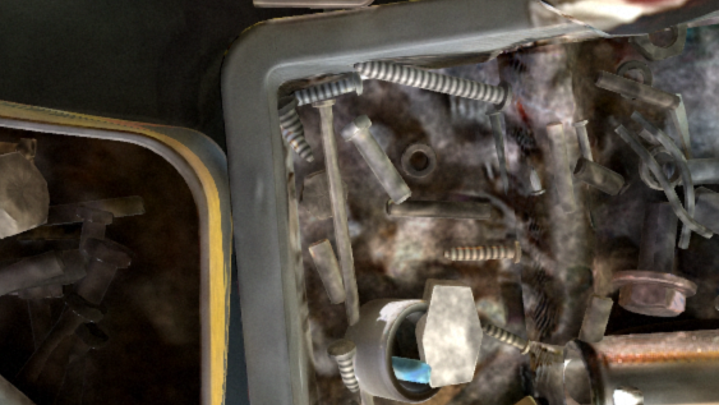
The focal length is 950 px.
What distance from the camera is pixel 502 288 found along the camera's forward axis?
269mm

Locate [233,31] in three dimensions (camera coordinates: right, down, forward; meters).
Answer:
(-0.035, -0.048, 0.265)

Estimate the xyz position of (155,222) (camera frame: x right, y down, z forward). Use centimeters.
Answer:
(-5.0, 0.5, 23.1)

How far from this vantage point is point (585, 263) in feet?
0.841

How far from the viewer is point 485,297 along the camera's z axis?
26.9 centimetres

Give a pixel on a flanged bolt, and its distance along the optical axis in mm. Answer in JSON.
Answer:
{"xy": [655, 263], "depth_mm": 259}

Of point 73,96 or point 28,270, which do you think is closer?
point 28,270

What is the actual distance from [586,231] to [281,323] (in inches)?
3.40

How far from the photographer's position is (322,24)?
22.6cm

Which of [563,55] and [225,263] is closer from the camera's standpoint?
[225,263]

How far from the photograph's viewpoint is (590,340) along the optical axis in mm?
247

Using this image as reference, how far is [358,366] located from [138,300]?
0.202ft

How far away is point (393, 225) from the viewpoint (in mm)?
265

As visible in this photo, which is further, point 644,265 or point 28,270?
point 644,265

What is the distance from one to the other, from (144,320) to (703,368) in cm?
14.0

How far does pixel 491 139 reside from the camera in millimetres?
267

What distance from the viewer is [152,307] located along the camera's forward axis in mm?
231

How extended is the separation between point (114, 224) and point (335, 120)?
2.69 inches

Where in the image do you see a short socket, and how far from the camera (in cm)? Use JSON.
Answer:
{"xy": [376, 331], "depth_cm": 25.0}
